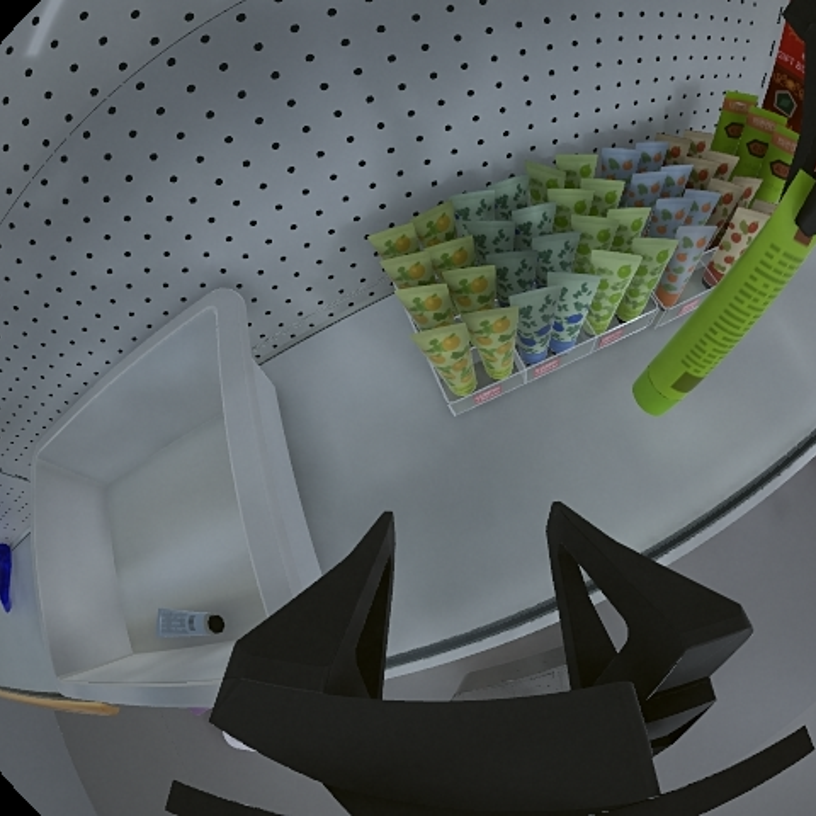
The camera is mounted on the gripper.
Operator: How far must the arm move sideways so the gripper is aligned with the lemon tube at pixel <420, 303>? Reply in plain English.
Robot: Maybe 2.3 centimetres left.
Operator: How far must the arm move sideways so the gripper is aligned with the white tray at pixel <194, 485>? Reply in plain English.
Robot: Maybe 28.5 centimetres left.
Operator: How far must the arm move sideways so the gripper is aligned with the small light blue tube at pixel <182, 621>? Reply in plain English.
Robot: Maybe 27.8 centimetres left.
Operator: How far must the arm move sideways so the gripper is aligned with the large bright green tube at pixel <779, 235>? Reply in plain English.
Robot: Maybe 12.1 centimetres right.
Operator: How far must the arm move sideways so the gripper is aligned with the spot at <691, 283>? Reply in plain English.
Robot: Maybe 25.1 centimetres right.
